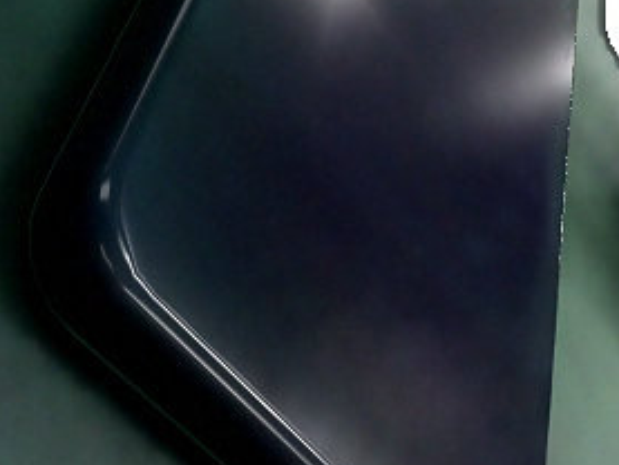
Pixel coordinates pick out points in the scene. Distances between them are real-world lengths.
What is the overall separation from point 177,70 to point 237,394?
0.033 metres

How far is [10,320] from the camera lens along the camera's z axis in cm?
10.3

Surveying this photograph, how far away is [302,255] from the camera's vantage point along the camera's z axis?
12.4 centimetres

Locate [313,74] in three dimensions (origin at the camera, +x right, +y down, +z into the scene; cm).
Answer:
(0.1, -1.9, 13.8)

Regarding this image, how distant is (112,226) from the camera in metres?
0.102

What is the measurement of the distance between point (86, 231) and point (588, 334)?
142 millimetres

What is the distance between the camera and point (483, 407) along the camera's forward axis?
0.491ft

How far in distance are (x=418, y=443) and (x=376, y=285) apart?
19mm

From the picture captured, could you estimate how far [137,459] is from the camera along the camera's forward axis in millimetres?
111

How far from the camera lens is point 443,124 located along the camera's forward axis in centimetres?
16.5

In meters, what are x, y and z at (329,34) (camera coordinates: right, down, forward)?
(0.003, -0.025, 0.144)

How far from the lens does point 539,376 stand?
168 mm

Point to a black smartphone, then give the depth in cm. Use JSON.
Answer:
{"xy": [369, 347], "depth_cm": 13.0}

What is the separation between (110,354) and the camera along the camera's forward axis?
106mm

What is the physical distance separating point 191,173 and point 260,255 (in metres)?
0.012
